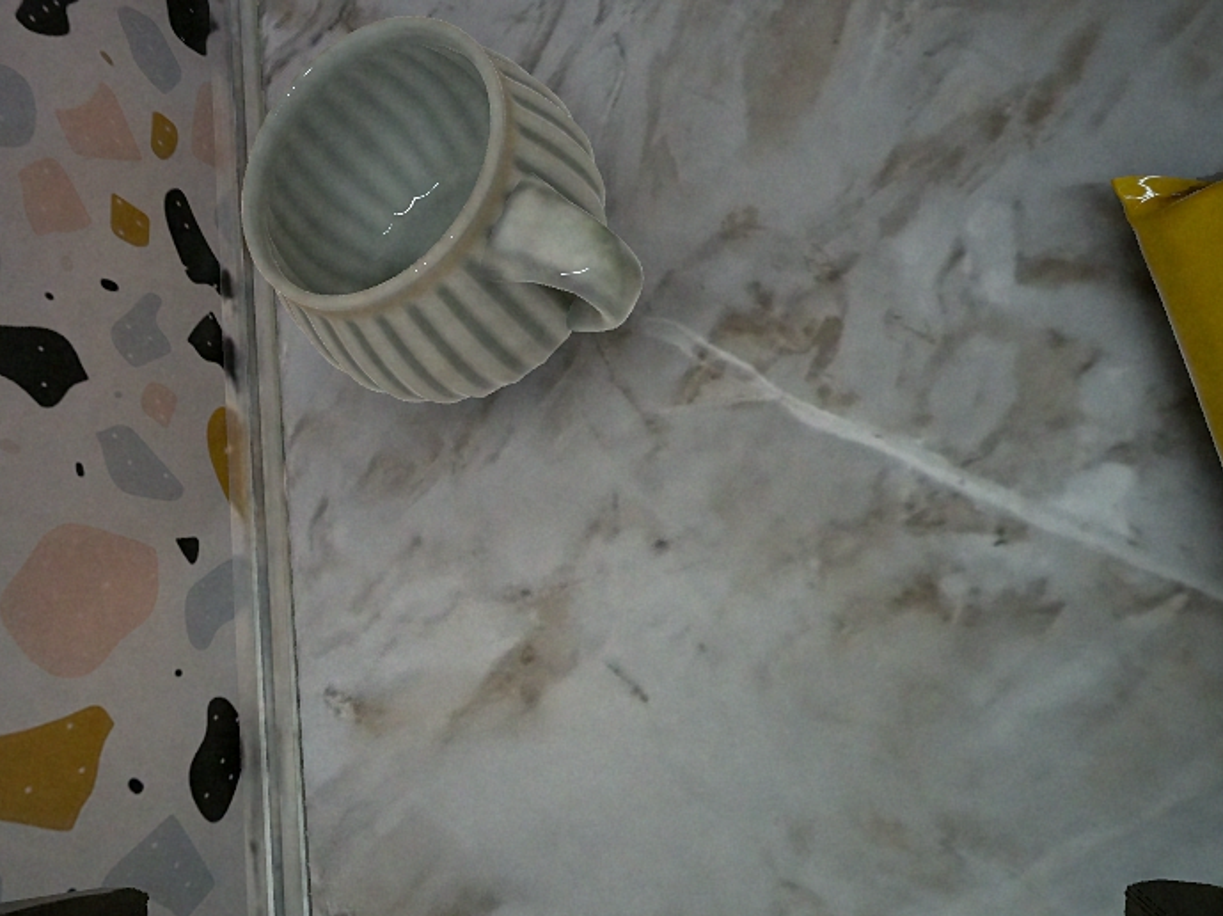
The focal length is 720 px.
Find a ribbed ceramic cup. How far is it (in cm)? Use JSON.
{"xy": [355, 171], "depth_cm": 25.2}
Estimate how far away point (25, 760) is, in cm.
24.3
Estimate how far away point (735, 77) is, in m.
0.237
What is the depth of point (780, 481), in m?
0.209
